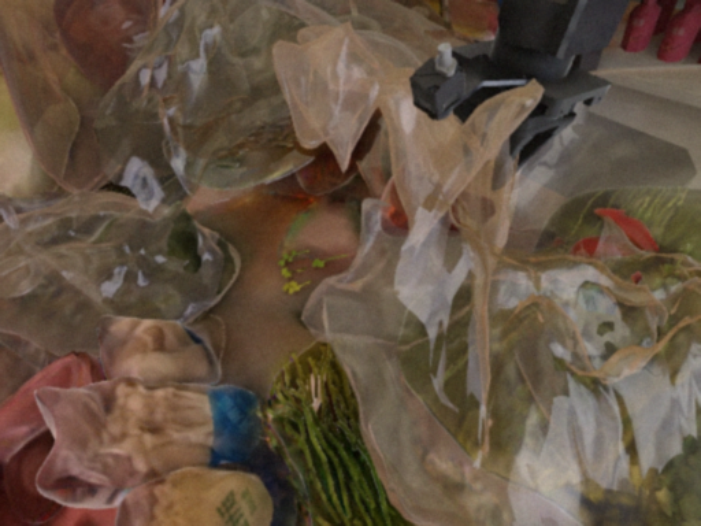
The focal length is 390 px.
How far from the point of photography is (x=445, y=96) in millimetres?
244

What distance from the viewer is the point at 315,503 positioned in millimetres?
389

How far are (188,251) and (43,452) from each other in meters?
0.295

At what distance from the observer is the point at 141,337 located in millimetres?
457

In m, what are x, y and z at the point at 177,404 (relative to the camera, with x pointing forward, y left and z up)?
(0.423, 0.187, -0.153)

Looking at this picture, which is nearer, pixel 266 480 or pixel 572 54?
pixel 572 54

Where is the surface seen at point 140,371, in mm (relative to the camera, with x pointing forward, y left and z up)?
(422, 227, -117)

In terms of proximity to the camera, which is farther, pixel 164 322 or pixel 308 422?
pixel 164 322

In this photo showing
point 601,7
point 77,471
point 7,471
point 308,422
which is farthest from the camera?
point 7,471

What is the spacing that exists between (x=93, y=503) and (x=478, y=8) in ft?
6.198

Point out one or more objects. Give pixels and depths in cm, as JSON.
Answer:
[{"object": "bagged tan produce", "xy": [118, 445], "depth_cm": 35.1}]

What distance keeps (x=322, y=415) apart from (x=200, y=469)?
0.432 ft

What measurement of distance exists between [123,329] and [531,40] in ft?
1.658

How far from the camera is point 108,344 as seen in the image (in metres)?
0.471

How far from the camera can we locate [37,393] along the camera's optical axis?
331mm

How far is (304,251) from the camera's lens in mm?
570

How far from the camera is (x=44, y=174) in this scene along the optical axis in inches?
29.51

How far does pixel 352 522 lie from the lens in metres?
0.376
